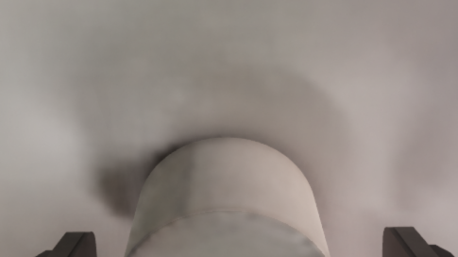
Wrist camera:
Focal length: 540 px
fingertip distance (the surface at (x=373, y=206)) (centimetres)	4.5
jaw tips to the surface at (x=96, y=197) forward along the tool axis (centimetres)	1.3
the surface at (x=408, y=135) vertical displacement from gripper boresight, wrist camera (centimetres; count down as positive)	-3.3
